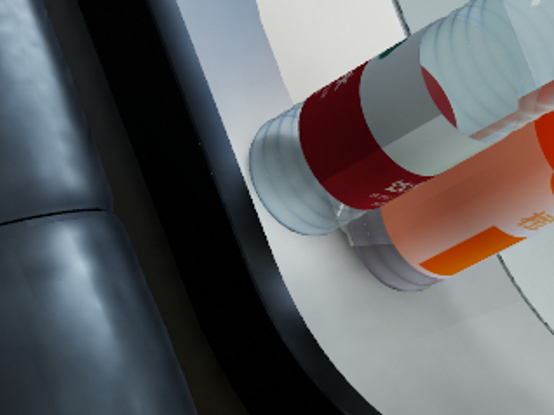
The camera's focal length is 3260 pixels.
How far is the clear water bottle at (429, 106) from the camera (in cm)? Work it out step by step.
Physical size ≈ 6.2 cm
Edges: (395, 45), (461, 162)
Size in the image = √((461 − 395)² + (162 − 45)²) = 134 px
Depth = focal length × physical size ÷ size in the image = 3260 × 6.2 ÷ 134 = 150.8 cm
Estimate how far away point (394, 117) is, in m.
1.490
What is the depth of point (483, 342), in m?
1.611
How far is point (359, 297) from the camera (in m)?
1.578
